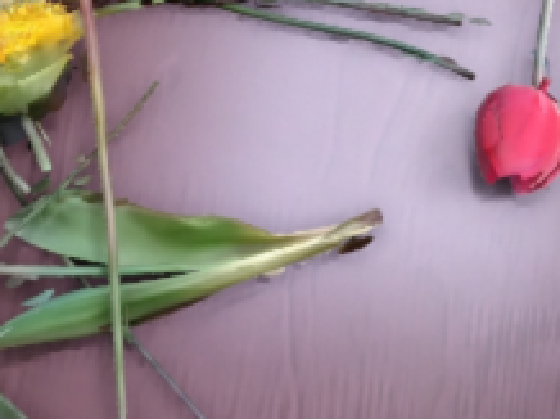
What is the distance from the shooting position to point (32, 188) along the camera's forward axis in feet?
2.28

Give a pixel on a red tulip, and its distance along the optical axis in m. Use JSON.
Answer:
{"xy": [517, 127], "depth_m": 0.679}

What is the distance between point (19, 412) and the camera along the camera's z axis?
676mm

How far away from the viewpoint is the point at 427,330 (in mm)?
699

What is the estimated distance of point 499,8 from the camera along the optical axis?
28.33 inches

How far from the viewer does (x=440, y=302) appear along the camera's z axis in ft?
2.30

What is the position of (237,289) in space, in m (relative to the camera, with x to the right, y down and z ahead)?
(-0.018, 0.035, 0.700)

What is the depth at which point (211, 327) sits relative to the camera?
0.70 metres

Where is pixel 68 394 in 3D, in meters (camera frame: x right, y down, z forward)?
(-0.091, 0.079, 0.692)

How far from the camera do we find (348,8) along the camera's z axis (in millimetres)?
718

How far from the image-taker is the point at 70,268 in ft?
2.23

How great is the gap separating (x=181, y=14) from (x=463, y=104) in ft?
0.43
